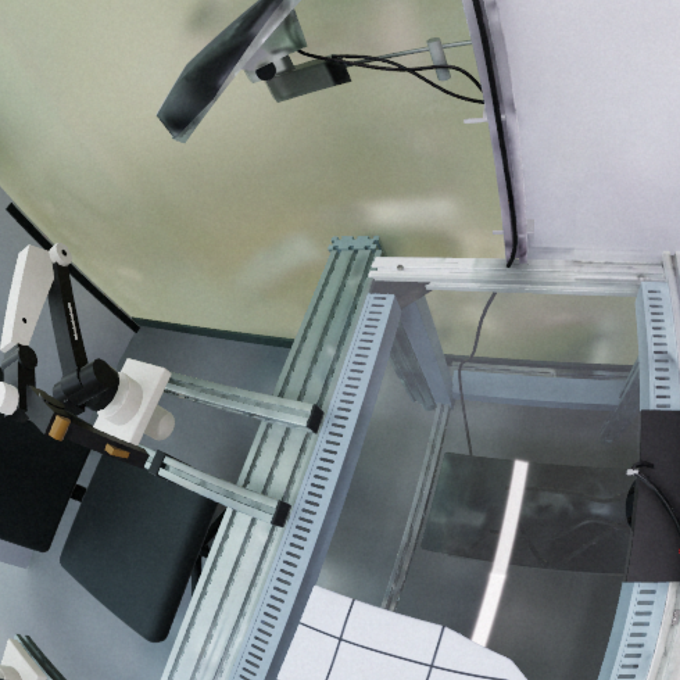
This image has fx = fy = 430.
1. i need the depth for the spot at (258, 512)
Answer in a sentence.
The spot at (258, 512) appears at a camera distance of 45.7 centimeters.
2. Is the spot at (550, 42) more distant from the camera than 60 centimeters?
No.
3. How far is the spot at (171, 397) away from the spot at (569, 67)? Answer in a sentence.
In the real scene, the spot at (171, 397) and the spot at (569, 67) are separated by 173.3 centimeters, point to point.
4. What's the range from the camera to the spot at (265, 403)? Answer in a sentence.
The estimated depth of the spot at (265, 403) from the camera is 54.3 centimeters.
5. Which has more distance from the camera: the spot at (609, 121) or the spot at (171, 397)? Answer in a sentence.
Of the spot at (171, 397) and the spot at (609, 121), the camera is farther from the spot at (171, 397).
